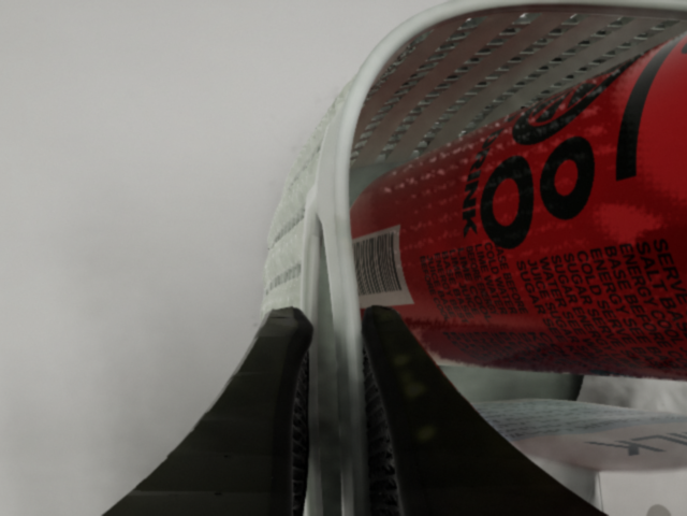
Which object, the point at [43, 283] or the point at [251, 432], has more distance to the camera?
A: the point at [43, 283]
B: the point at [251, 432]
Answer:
A
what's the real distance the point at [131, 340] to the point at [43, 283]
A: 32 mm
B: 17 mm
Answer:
A
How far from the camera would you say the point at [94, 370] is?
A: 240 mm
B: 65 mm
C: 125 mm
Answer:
A
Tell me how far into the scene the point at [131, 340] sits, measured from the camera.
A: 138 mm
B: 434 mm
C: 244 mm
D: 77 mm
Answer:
C
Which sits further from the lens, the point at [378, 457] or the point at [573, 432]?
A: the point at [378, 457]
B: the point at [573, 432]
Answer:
B
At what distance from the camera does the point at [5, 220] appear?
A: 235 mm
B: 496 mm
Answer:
A
